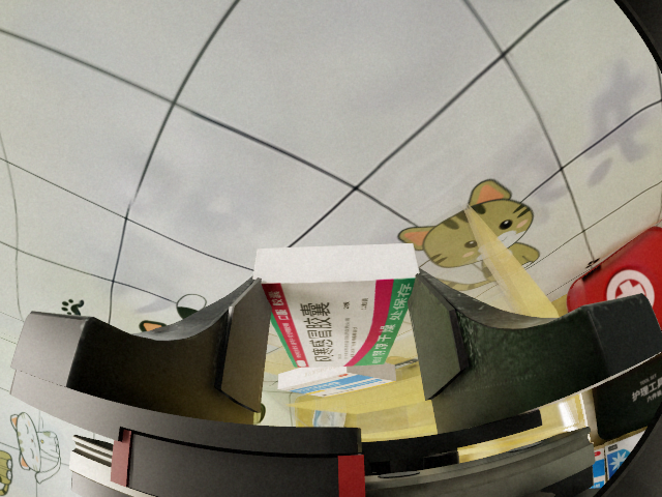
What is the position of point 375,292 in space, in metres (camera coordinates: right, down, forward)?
(0.021, 0.020, 0.137)

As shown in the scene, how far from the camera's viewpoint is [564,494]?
0.076ft

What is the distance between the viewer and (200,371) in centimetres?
7.2

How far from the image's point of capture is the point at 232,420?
0.090 metres

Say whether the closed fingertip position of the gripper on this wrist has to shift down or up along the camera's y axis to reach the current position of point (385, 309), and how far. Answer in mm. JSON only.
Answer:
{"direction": "down", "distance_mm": 22}

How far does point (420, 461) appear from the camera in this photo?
2.47 inches

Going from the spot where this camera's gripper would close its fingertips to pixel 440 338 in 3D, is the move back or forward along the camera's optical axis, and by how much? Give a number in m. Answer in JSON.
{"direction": "back", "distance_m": 0.046}

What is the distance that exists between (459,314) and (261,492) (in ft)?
0.252

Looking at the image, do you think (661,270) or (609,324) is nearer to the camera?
(609,324)

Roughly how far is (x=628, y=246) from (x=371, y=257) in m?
0.396

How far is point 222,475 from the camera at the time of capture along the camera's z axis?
2.5cm

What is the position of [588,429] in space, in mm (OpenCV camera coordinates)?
(38, 27, 28)

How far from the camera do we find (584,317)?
0.034 m

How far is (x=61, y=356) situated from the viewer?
31mm

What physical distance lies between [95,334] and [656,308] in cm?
47.1

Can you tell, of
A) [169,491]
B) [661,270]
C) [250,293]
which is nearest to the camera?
[169,491]

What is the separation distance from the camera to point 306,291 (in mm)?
135

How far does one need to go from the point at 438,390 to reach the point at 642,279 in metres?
0.378

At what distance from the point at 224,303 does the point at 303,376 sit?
247 mm

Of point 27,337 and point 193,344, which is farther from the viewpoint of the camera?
point 193,344

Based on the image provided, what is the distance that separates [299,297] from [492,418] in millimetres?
98

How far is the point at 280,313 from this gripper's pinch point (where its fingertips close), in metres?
0.039

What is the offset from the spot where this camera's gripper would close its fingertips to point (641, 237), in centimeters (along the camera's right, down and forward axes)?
(40.6, -2.3, 10.5)

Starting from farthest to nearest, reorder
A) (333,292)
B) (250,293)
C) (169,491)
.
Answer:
(333,292)
(250,293)
(169,491)

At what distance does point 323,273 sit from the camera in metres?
0.131

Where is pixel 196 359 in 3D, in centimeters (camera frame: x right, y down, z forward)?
(-3.5, 2.9, 7.0)
